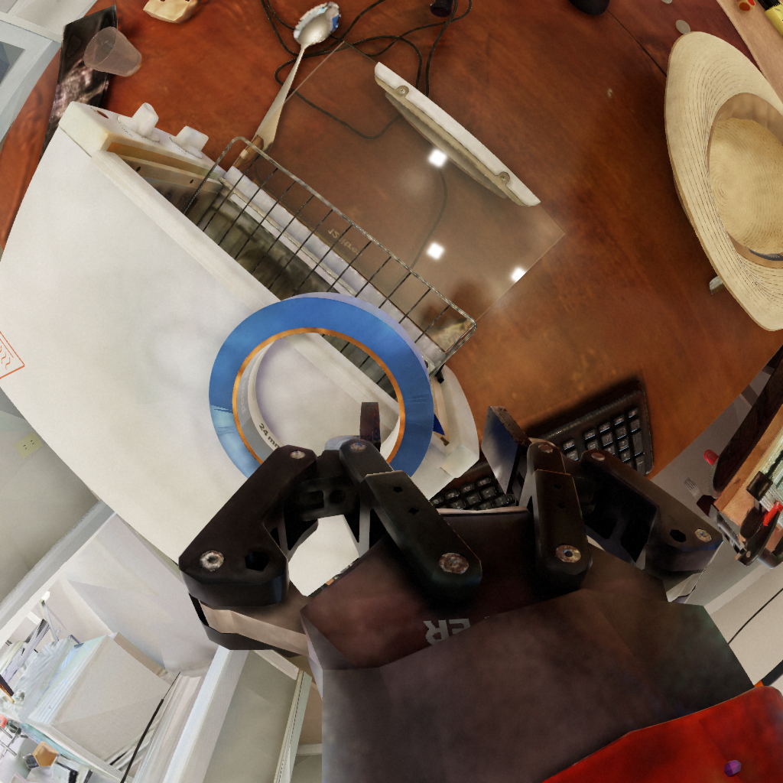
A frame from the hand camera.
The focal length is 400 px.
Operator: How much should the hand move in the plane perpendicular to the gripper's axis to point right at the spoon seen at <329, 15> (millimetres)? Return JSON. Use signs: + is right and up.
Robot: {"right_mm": -63, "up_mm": 331}
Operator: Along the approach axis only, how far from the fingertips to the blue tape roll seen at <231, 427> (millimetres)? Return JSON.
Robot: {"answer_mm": 17}
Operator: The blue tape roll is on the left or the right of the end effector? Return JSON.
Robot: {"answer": "left"}
